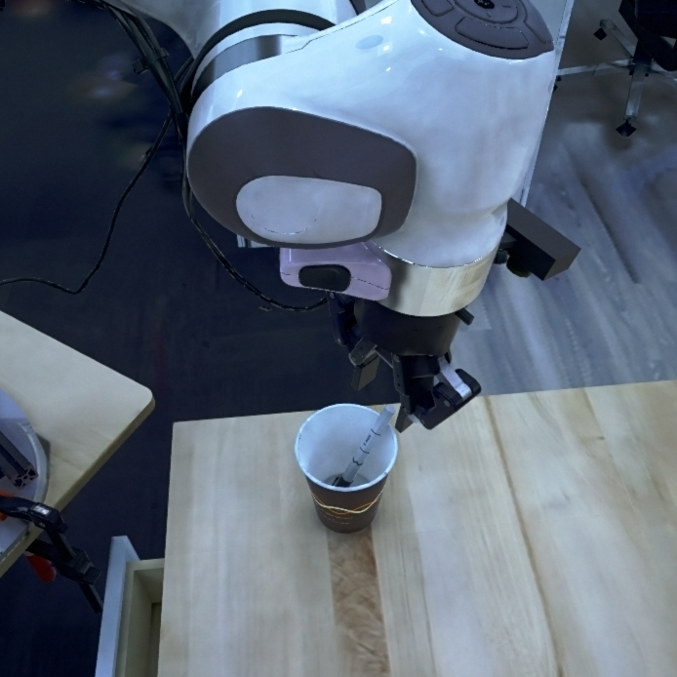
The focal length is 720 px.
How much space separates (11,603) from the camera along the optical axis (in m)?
1.526

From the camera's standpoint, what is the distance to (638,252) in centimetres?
221.6

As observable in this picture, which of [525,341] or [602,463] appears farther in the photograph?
[525,341]

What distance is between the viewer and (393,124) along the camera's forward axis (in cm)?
32.9

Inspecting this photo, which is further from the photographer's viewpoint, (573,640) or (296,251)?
(573,640)

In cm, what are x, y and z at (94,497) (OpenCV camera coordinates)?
(-57.2, 37.3, 168.7)

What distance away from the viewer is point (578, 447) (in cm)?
74.3

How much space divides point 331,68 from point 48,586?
152.2 centimetres

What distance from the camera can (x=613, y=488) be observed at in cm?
71.2

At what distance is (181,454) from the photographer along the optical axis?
743mm

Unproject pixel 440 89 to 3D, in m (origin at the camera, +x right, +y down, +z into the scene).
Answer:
(0.044, -0.108, 0.315)

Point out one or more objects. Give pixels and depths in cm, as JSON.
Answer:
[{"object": "slender stick", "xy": [357, 463], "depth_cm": 64.6}]

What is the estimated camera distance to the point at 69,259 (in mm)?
2225

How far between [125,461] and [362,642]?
125.5 centimetres

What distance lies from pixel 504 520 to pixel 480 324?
137.7 cm

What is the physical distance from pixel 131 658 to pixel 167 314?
4.405ft

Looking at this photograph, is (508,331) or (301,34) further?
(508,331)

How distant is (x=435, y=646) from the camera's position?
615mm
